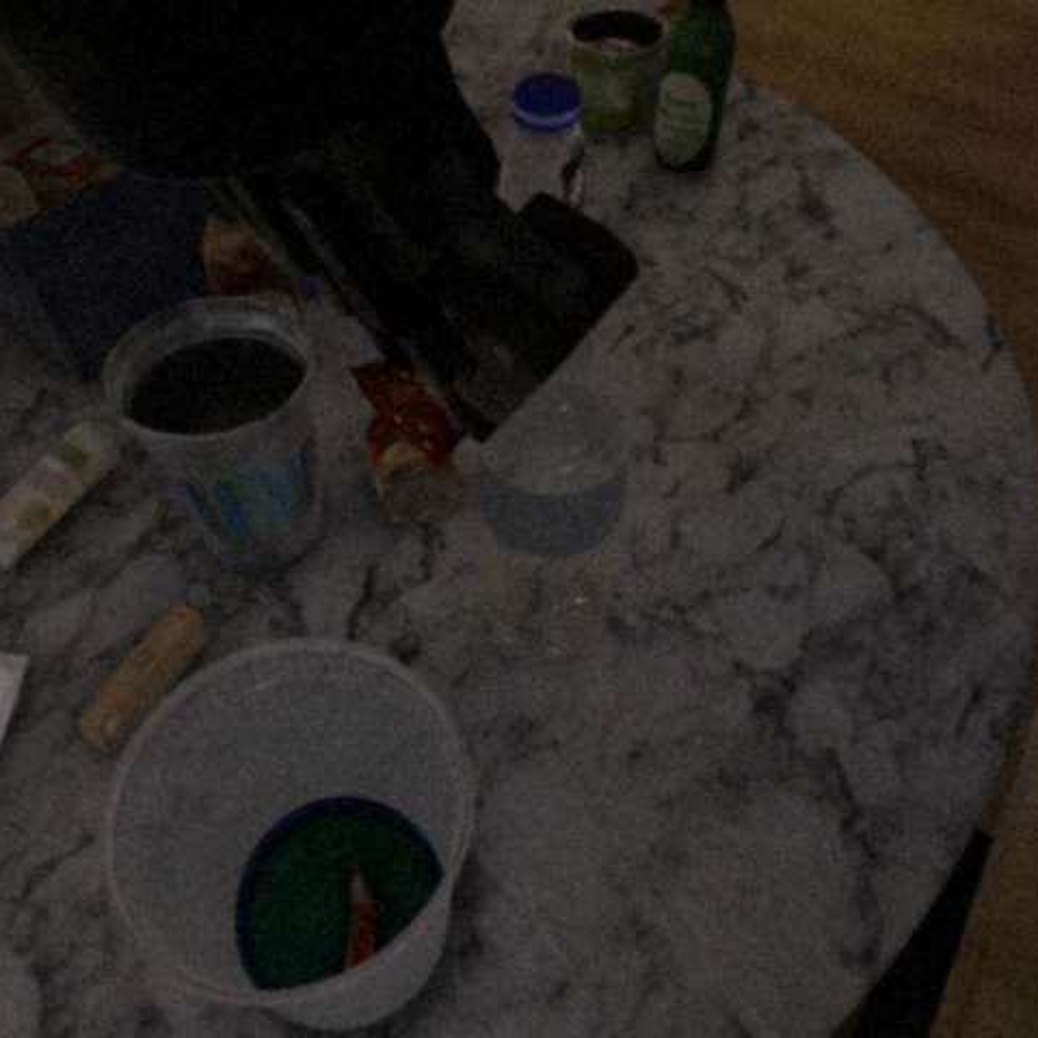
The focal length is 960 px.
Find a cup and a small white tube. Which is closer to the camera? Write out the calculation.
Cup: pixel (230, 437), depth ≈ 42.2 cm
Small white tube: pixel (24, 524), depth ≈ 52.1 cm
Compare the depths: 42.2 < 52.1
Closer to the camera: cup
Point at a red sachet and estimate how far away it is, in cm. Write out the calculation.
Location: (414, 418)
Endpoints: (369, 363), (453, 447)
Apparent size = √((453 - 369)² + (447 - 363)²) = 119 px
Actual size ≈ 3.3 cm
Depth = focal length × actual size / apparent size = 960 × 3.3 / 119 = 26.6 cm
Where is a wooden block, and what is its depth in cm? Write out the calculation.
Location: (143, 684)
Endpoints: (90, 743), (196, 611)
Apparent size = √((196 - 90)² + (743 - 611)²) = 169 px
Actual size ≈ 7.7 cm
Depth = focal length × actual size / apparent size = 960 × 7.7 / 169 = 43.7 cm
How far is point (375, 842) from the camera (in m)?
0.404
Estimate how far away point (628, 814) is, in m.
0.432
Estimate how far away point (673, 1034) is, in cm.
37.8
